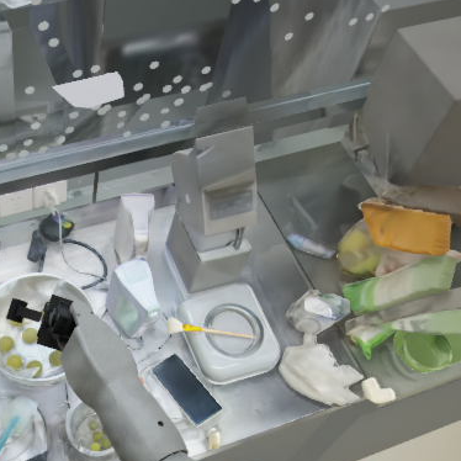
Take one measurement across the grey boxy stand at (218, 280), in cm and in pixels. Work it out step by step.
Actual size ≈ 55.8 cm
Edge pixels: (201, 138), (231, 382)
Size in the image = sqrt((231 - 201)^2 + (382 - 138)^2) = 246 px
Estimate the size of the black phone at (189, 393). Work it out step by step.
Actual size ≈ 16.3 cm
Edge pixels: (162, 360), (209, 418)
Size in the image = sqrt((209 - 162)^2 + (418 - 360)^2) = 75 px
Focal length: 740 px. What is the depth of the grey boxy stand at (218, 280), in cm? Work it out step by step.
Depth = focal length * actual size / size in the image = 740 * 55.8 / 246 = 167.9 cm
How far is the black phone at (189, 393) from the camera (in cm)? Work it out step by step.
Depth = focal length * actual size / size in the image = 740 * 16.3 / 75 = 160.8 cm
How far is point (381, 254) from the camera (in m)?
1.887
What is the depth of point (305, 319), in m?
1.766
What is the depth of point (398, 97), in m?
1.873
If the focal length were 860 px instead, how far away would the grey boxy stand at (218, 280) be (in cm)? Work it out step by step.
Depth = focal length * actual size / size in the image = 860 * 55.8 / 246 = 195.1 cm
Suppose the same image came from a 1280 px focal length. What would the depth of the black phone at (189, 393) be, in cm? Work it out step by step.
Depth = focal length * actual size / size in the image = 1280 * 16.3 / 75 = 278.2 cm
